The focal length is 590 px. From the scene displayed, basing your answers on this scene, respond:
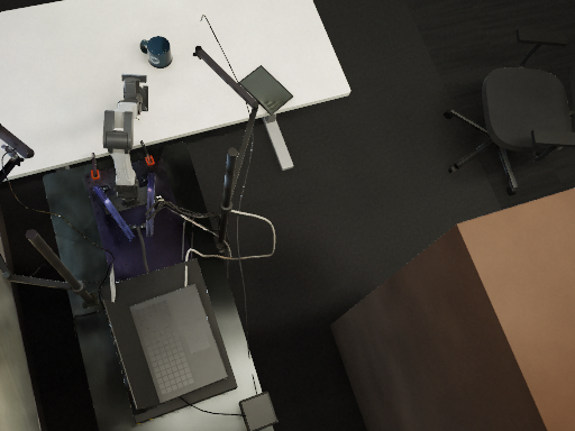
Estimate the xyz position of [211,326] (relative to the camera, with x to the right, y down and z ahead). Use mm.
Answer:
(-268, 391, 2093)

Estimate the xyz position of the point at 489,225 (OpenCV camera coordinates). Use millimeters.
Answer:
(517, 24, 1519)

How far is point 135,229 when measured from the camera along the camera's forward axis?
7.367ft

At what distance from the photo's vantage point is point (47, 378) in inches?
111.78

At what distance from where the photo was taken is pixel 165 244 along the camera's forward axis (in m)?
2.247

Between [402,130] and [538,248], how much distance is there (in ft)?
6.954

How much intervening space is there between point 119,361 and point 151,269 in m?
0.359

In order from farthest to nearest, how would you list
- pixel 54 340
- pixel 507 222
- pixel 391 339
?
pixel 54 340 > pixel 391 339 > pixel 507 222

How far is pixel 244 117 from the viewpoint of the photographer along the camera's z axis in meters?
2.498

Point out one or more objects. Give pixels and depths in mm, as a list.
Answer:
- dark blue mug (155, 48): 2445 mm
- laptop (160, 363): 2009 mm
- tablet (259, 85): 2537 mm

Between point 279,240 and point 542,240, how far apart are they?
1.837 meters

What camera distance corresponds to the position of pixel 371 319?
2.375 m

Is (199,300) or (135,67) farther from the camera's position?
(135,67)

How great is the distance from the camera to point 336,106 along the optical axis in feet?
11.637

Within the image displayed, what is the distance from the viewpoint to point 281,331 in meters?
3.058

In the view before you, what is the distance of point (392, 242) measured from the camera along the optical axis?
3.301m

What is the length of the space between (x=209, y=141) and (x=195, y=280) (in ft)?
4.556

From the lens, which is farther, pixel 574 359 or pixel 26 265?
pixel 26 265
